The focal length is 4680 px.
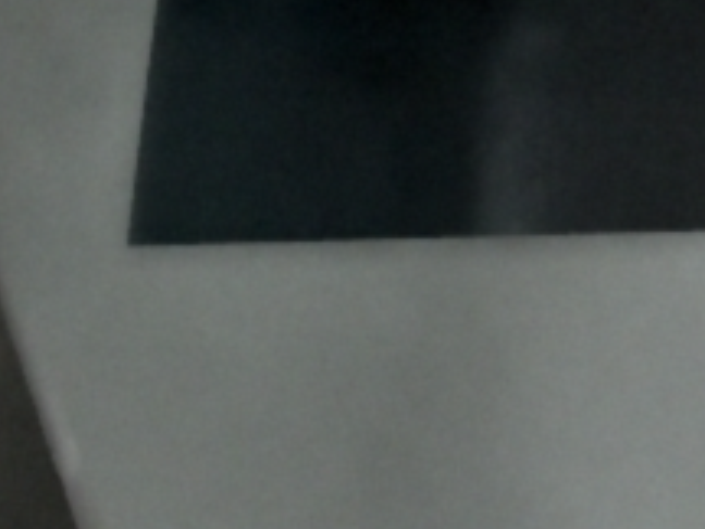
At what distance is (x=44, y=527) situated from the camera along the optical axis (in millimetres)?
2054

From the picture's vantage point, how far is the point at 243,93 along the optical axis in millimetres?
1554

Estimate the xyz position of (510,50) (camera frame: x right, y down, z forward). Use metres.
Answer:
(0.052, -0.071, 1.546)

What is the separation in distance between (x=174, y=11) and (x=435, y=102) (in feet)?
0.338

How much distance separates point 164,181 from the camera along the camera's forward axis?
1.537 meters

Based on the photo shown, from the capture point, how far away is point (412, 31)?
1558 mm

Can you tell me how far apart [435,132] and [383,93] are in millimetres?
25

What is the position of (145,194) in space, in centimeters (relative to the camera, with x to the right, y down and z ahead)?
(-6.8, -2.3, 153.5)

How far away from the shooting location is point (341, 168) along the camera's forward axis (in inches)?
60.18

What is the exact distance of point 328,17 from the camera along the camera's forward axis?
1.569 m

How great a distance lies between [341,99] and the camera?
1545mm

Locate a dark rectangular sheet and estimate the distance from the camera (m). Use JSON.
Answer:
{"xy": [631, 21], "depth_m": 1.546}

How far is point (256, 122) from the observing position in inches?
60.86
